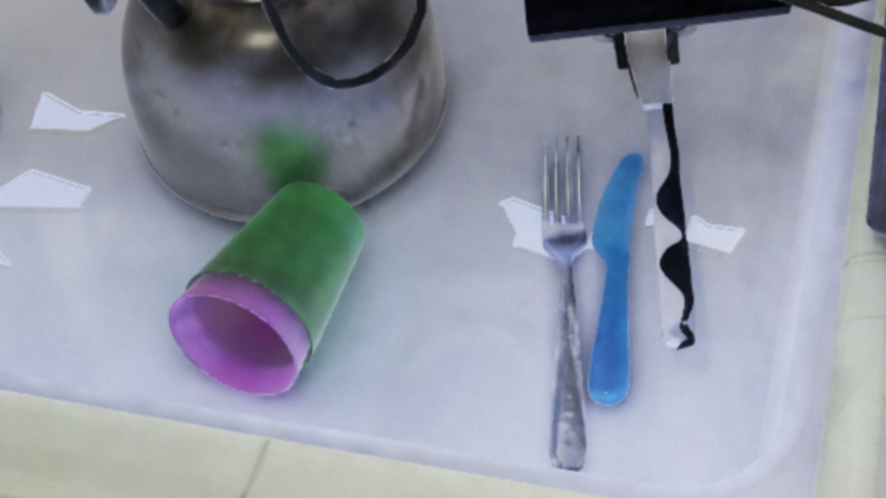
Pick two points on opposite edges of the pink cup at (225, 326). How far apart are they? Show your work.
Physical size ≈ 7.8 cm
Opposite edges: (175, 301), (302, 364)
Size in pixels = √((302 − 175)² + (364 − 301)²) = 142 px
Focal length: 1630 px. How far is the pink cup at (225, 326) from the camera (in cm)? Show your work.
Distance = focal length × physical size ÷ size in pixels = 1630 × 7.8 ÷ 142 = 89.5 cm
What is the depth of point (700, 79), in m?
1.050
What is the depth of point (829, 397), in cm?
71.2
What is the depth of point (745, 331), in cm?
91.9
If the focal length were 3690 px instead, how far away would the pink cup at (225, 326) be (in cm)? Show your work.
Distance = focal length × physical size ÷ size in pixels = 3690 × 7.8 ÷ 142 = 202.7 cm
